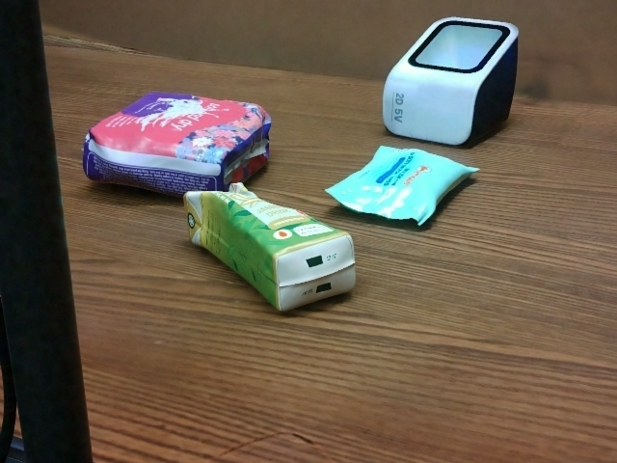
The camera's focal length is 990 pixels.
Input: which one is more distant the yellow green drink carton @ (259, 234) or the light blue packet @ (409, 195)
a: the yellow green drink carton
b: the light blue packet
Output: b: the light blue packet
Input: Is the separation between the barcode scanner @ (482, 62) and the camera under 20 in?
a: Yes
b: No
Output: b: No
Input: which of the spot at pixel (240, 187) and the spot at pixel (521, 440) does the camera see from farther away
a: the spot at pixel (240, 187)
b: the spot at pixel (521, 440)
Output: a: the spot at pixel (240, 187)
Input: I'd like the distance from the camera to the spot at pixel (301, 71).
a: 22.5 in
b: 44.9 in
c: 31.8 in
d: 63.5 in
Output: b: 44.9 in
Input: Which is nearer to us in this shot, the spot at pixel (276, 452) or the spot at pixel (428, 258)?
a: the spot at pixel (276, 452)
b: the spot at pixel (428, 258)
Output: a: the spot at pixel (276, 452)
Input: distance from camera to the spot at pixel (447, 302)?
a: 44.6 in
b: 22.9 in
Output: b: 22.9 in
